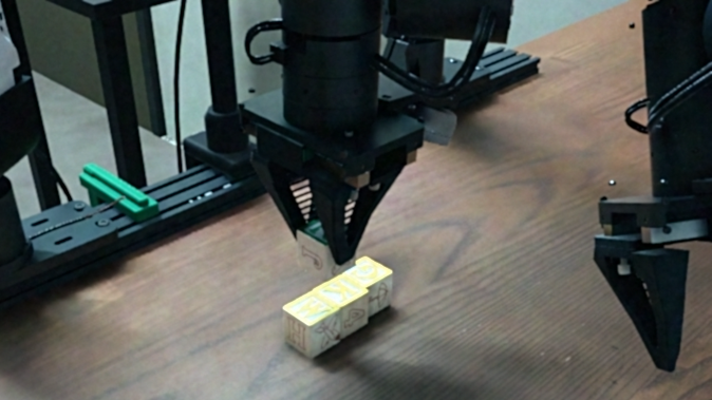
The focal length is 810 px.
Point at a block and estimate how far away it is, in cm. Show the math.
Pixel: (319, 253)
Opposite edges: (296, 232), (342, 273)
Size in the image = √((342 - 296)² + (273 - 232)²) = 62 px
Real size ≈ 4.1 cm
Distance from the camera = focal length · real size / size in the image = 810 · 4.1 / 62 = 53.6 cm
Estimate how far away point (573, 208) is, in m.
0.738
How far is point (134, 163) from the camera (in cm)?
150.7
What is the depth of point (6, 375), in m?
0.567
